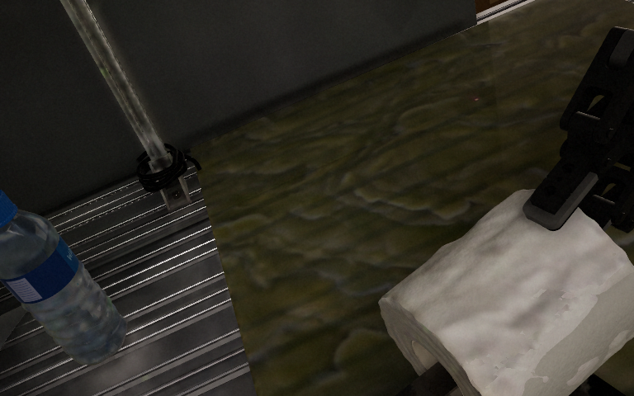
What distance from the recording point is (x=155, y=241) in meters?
0.651

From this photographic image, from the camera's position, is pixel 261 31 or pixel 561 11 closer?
pixel 261 31

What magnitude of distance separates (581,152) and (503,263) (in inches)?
2.82

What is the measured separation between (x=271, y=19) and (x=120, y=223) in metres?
0.312

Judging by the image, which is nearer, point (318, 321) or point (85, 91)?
point (318, 321)

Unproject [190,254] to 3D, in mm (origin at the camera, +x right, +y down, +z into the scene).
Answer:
(-134, 60, 616)

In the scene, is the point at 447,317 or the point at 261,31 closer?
the point at 447,317

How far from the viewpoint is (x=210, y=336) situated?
20.49 inches

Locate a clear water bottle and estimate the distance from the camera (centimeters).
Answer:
[23, 245], 44.7 centimeters

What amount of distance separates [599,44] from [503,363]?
552 mm

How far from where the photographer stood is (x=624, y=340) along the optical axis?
0.312 meters

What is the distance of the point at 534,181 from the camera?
553mm

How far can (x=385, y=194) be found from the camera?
0.601 metres

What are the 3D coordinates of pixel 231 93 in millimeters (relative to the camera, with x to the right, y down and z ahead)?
(-112, -137, 764)

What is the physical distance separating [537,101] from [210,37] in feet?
1.287

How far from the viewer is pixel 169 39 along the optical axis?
27.61 inches

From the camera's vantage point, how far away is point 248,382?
1.546 ft

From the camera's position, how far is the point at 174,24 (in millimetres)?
694
